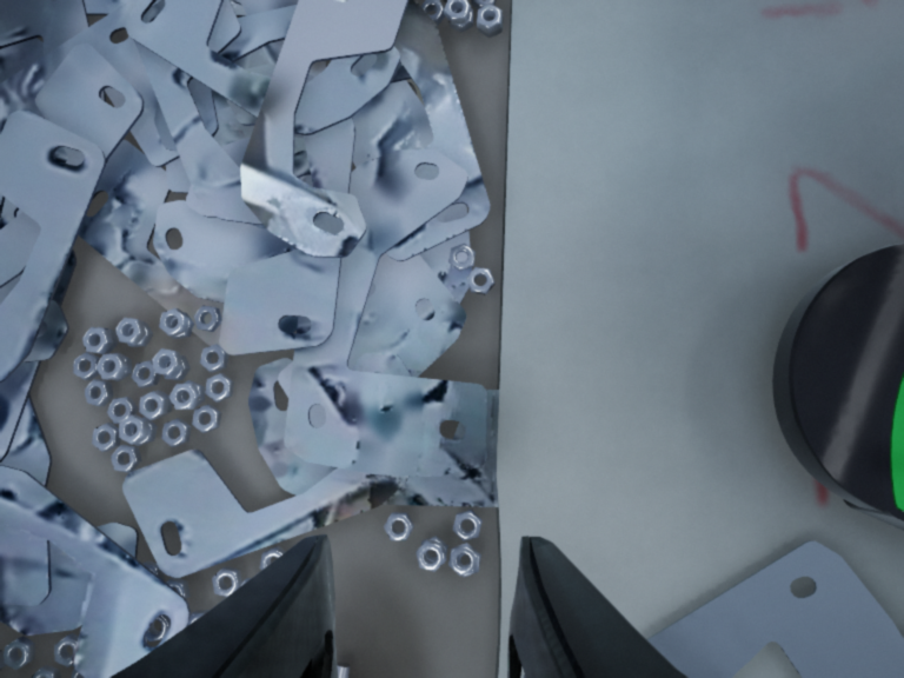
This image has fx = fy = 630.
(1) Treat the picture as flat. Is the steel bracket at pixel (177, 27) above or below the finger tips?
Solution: Above.
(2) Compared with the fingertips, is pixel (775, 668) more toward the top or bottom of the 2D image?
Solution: Bottom.
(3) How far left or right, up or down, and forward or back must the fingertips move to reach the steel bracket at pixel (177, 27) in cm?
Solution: 7.7 cm left, then 8.1 cm up, then 13.8 cm forward.
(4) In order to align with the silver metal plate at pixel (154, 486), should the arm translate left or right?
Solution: Left.
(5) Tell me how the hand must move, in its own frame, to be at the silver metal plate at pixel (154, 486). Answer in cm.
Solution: 7.7 cm left, then 3.7 cm down, then 7.8 cm forward.
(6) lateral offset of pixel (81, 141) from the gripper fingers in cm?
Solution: 10.2 cm left.
